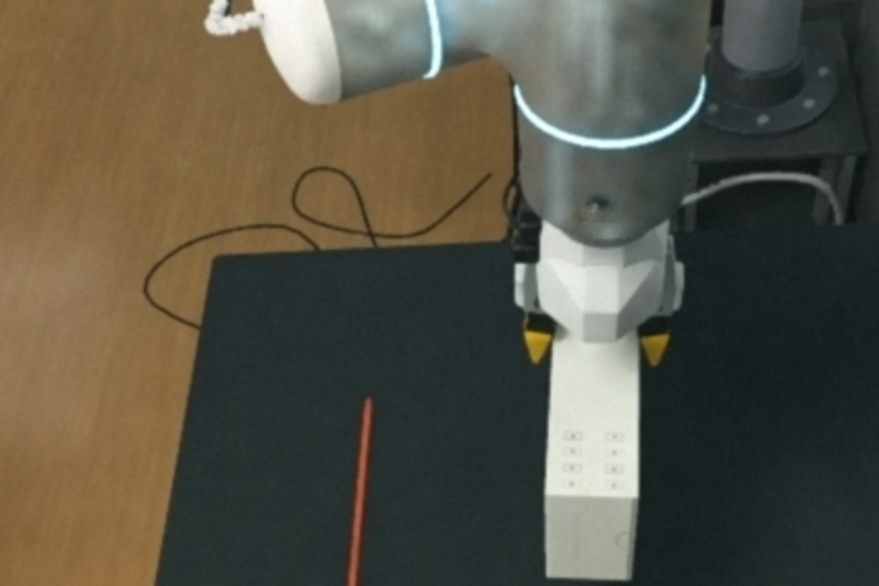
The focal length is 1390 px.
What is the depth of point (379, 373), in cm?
124.6
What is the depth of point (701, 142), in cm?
196.1
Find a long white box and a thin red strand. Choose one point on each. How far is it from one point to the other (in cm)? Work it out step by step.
Long white box: pixel (587, 535), depth ≈ 94.6 cm
Thin red strand: pixel (354, 566), depth ≈ 112.5 cm
Gap across the image ≈ 17.8 cm
Depth gap = 112.5 − 94.6 = 17.9 cm
Straight-line distance = √(gap across the image² + depth gap²) = √(17.8² + 17.9²) = 25.2 cm
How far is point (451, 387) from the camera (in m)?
1.229
